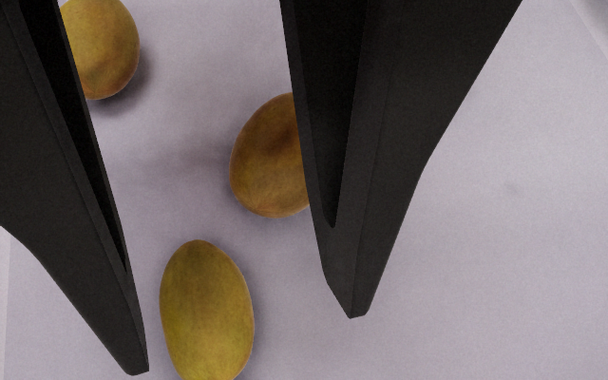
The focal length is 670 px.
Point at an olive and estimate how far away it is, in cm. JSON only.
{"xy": [197, 301], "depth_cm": 14.5}
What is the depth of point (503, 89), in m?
0.217
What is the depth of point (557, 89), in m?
0.219
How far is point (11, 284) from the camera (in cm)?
16.8
